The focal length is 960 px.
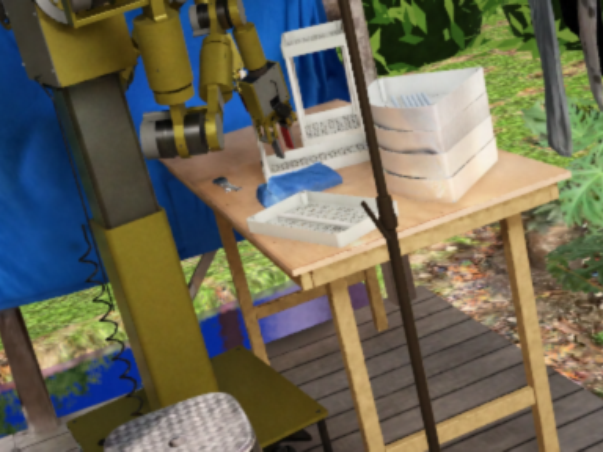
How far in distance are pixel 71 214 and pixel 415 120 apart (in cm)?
135.5

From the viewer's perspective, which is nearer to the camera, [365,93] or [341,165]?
[365,93]

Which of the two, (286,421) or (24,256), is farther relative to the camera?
(24,256)

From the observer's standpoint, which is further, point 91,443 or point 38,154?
point 38,154

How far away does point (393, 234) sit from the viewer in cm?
148.1

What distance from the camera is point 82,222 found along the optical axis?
2843 millimetres

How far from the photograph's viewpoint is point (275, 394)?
2.286 metres

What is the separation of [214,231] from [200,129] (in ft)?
4.061

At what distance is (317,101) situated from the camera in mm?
2973

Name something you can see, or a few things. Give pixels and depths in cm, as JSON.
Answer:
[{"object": "black tripod stand", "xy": [385, 226], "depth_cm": 147.3}]

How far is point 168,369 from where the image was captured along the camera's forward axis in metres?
2.154

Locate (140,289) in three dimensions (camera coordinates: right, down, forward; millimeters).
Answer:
(-351, 139, 2086)

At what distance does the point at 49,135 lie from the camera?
2.759 meters

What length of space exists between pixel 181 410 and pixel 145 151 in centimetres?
51.2

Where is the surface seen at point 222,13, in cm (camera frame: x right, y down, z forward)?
(-15.8, -42.4, 190.5)

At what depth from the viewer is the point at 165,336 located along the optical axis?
2.135 metres

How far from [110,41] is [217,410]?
74.7 cm

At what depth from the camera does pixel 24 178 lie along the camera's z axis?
2.759 meters
